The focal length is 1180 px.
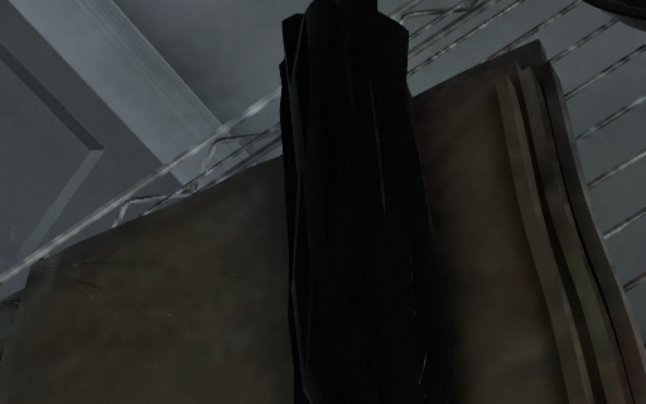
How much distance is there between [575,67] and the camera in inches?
38.52

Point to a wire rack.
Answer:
[225, 129]

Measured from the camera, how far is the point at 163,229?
624 millimetres

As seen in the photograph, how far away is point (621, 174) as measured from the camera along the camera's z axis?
105.5 cm

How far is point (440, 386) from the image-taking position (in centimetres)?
42.2

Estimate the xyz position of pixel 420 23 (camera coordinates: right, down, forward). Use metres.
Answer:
(0.078, -0.143, 0.945)

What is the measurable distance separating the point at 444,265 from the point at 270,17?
0.491 metres

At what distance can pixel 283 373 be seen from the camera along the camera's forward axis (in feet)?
1.630

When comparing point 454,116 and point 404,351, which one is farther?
point 454,116

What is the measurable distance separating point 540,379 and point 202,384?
164 mm

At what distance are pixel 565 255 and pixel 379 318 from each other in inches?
3.04

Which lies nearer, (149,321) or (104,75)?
(149,321)

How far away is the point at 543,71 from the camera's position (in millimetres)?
537

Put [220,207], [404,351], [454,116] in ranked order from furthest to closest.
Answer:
1. [220,207]
2. [454,116]
3. [404,351]

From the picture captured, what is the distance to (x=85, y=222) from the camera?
713mm

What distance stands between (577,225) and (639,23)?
0.306 ft

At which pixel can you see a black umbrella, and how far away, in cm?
[336,51], 54.8 cm

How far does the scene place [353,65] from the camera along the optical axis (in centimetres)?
54.7

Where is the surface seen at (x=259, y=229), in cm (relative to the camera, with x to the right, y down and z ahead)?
(-3.1, 1.3, 57.6)
